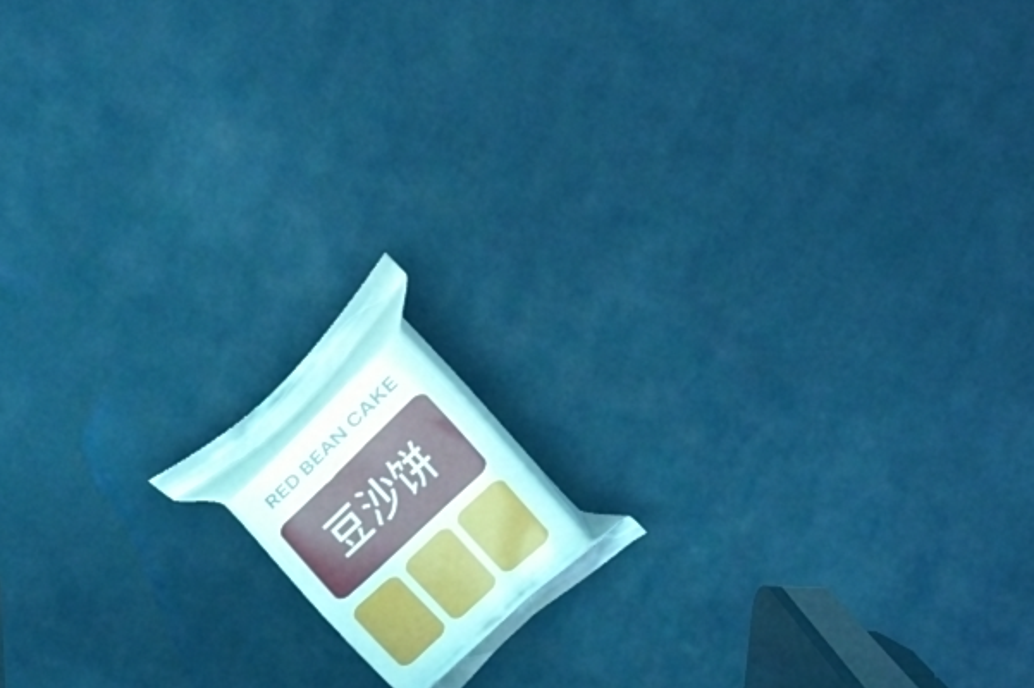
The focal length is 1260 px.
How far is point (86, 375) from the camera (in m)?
0.371
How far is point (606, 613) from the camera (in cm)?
38.9
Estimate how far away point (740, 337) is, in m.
0.369
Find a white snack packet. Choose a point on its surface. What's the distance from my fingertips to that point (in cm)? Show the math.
Where the fingertips would meet: at (377, 633), depth: about 15.0 cm
White snack packet: at (449, 556), depth: about 35.4 cm
Forward = object depth - fingertip depth = 35.4 - 15.0 = 20.4 cm
Right of the fingertips: about 1.8 cm
Down from the fingertips: about 1.8 cm
Total distance = sqrt(forward^2 + right^2 + down^2) = sqrt(20.4^2 + 1.8^2 + 1.8^2) = 20.6 cm
